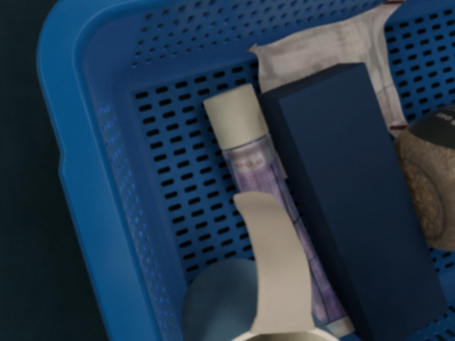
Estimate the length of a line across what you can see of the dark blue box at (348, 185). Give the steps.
Real size: about 16.6 cm
Opposite edges: (309, 75), (404, 339)
Apparent size = sqrt((404 - 309)^2 + (339 - 75)^2) = 281 px
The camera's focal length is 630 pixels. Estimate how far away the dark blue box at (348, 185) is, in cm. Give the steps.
Depth = focal length * real size / apparent size = 630 * 16.6 / 281 = 37.2 cm
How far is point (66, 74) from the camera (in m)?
0.25
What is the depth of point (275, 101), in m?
0.34
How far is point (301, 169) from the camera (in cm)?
34.6
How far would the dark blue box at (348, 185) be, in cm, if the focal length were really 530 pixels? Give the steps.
Depth = focal length * real size / apparent size = 530 * 16.6 / 281 = 31.3 cm
